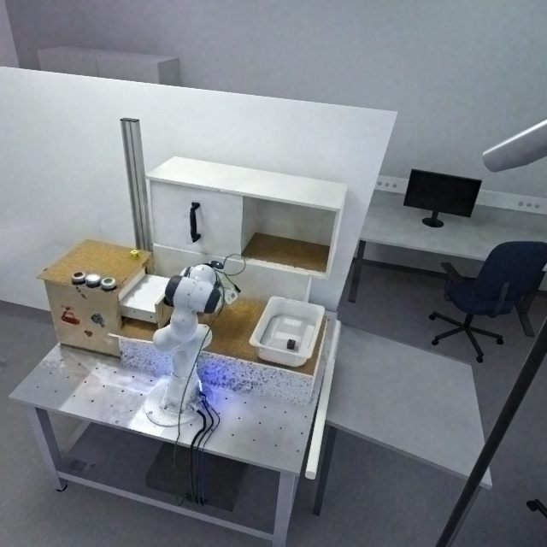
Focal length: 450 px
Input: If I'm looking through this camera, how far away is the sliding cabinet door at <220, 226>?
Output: Around 2.32m.
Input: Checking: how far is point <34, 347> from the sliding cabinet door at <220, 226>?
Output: Around 2.15m.
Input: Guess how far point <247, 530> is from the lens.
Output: Around 2.23m.
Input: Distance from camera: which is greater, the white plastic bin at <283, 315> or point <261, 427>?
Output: The white plastic bin at <283, 315>.
